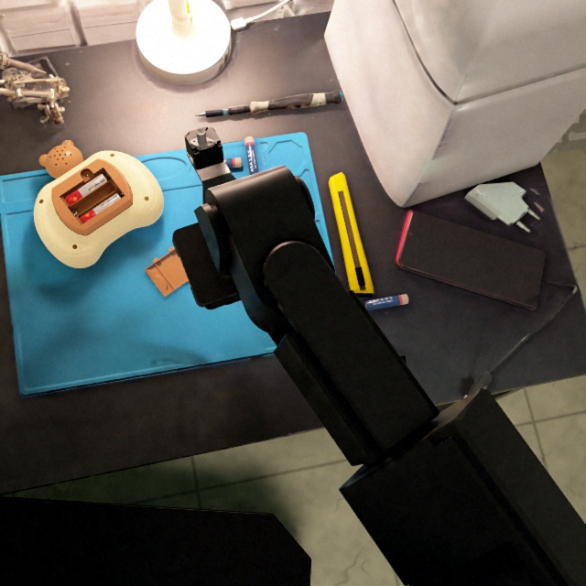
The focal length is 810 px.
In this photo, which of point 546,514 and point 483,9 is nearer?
point 546,514

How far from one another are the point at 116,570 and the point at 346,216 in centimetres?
67.0

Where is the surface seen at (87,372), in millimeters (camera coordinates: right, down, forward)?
(-199, 77, 785)

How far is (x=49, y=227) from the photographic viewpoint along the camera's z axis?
78.3cm

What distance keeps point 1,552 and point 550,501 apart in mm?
915

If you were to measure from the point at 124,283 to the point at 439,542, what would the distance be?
0.43 metres

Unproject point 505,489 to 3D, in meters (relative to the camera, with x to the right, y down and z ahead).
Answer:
(0.127, 0.117, 0.484)

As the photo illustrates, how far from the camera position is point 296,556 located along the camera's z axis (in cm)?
120.0

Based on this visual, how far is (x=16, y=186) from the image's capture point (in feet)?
2.73

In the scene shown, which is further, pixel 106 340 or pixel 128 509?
pixel 128 509

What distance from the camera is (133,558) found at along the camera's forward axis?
118.5 centimetres

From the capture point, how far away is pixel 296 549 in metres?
1.20

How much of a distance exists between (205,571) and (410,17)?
86.1cm

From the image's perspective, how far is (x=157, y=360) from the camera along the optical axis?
0.79m

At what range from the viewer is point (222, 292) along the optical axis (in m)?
0.64

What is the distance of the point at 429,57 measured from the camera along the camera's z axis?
62.1 centimetres

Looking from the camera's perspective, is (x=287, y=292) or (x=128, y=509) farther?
(x=128, y=509)
